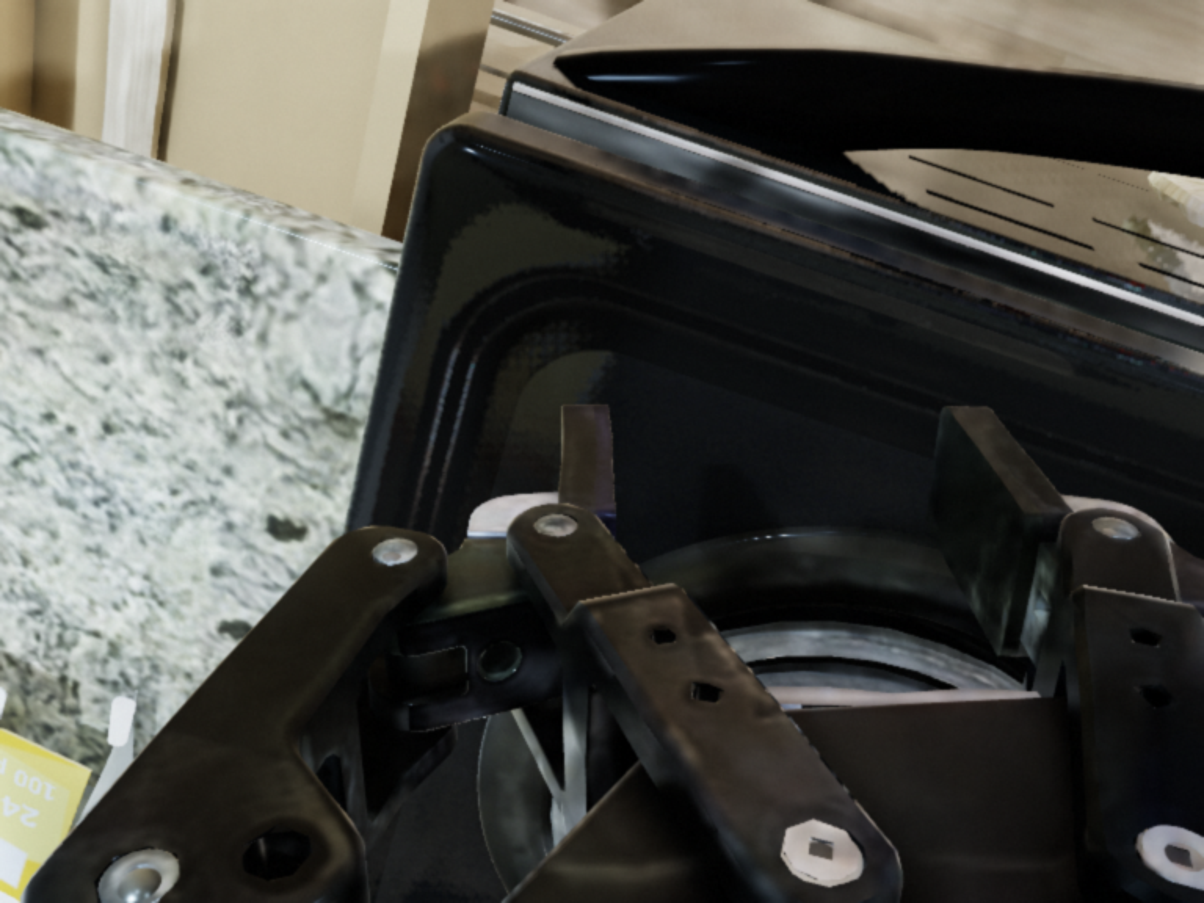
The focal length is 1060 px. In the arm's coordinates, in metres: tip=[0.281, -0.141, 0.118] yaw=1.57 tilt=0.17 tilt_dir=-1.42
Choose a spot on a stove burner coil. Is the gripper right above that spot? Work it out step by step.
Stove burner coil: pixel (789, 643)
Spot straight below the gripper: (769, 338)
Offset right in the image ~ 0.012 m
Offset up in the image ~ -0.074 m
Image right, in the arm's axes = (cos(yaw), sin(yaw)) = (cos(1.57), sin(1.57)) = (0.001, 1.000)
Image up, in the arm's axes = (-sin(yaw), cos(yaw)) = (-1.000, 0.001)
Move = offset right * image right + offset up * image up = 0.012 * (0.001, 1.000) + (-0.074) * (-1.000, 0.001) = (0.074, 0.012) m
Goal = tip + move = (0.281, -0.141) + (0.074, 0.012) = (0.355, -0.129) m
Length of the move = sqrt(0.074**2 + 0.012**2) = 0.075 m
Lined up (within 0.02 m)? 0.075 >= 0.02, so no
